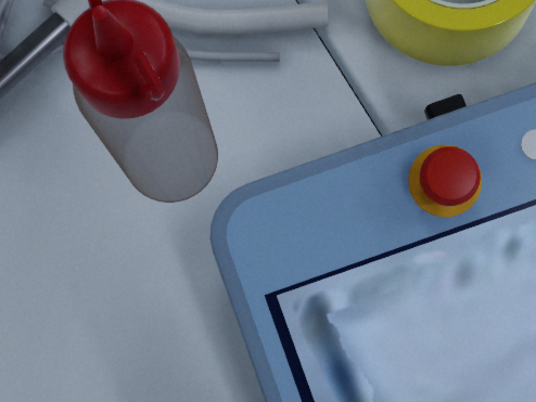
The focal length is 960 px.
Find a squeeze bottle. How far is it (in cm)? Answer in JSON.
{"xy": [177, 148], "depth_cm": 48.6}
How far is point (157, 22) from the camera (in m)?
0.417
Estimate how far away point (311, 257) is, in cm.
52.5
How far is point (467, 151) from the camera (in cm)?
52.9
